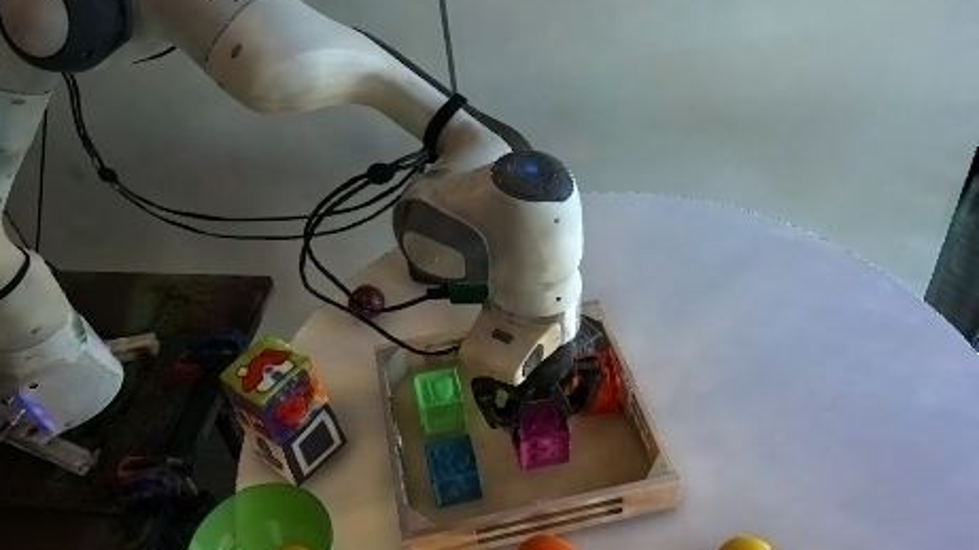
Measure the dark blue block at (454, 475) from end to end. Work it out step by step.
Real size ≈ 7.2 cm
Edges: (446, 439), (460, 503)
Size in the image = sqrt((460 - 446)^2 + (503 - 439)^2) = 66 px
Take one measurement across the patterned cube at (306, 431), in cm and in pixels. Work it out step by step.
Real size ≈ 11.2 cm
Edges: (259, 457), (337, 416)
Size in the image = sqrt((337 - 259)^2 + (457 - 416)^2) = 88 px
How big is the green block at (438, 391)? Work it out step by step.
Real size ≈ 7.3 cm
Edges: (434, 371), (446, 430)
Size in the image = sqrt((446 - 434)^2 + (430 - 371)^2) = 60 px
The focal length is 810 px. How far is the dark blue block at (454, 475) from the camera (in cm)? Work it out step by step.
Distance from the camera = focal length * real size / size in the image = 810 * 7.2 / 66 = 88.4 cm
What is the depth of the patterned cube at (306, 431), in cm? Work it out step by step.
Distance from the camera = focal length * real size / size in the image = 810 * 11.2 / 88 = 103.1 cm
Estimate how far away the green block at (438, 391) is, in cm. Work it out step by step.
Distance from the camera = focal length * real size / size in the image = 810 * 7.3 / 60 = 98.5 cm
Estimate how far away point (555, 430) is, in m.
0.88
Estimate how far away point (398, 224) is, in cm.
74.4
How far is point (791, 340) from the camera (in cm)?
103.5
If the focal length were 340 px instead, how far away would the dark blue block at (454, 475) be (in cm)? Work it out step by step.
Distance from the camera = focal length * real size / size in the image = 340 * 7.2 / 66 = 37.1 cm
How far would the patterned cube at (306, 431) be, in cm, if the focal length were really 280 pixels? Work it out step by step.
Distance from the camera = focal length * real size / size in the image = 280 * 11.2 / 88 = 35.6 cm
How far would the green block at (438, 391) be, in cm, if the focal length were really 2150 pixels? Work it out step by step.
Distance from the camera = focal length * real size / size in the image = 2150 * 7.3 / 60 = 261.6 cm
